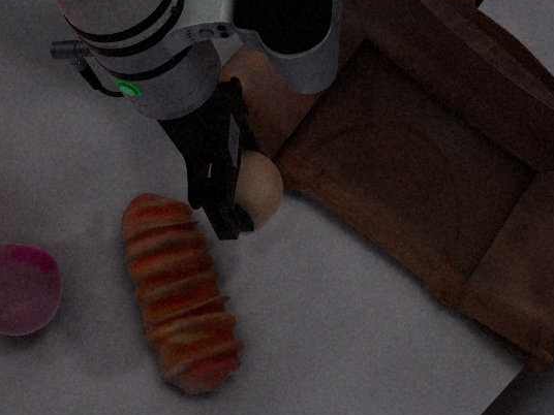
camera-to-surface at 188,90 distance (cm): 47.3
farther target (the pink toy fruit located at 22,282, the brown handbag located at 421,116): brown handbag
camera range to the surface at 199,345 (cm): 63.8
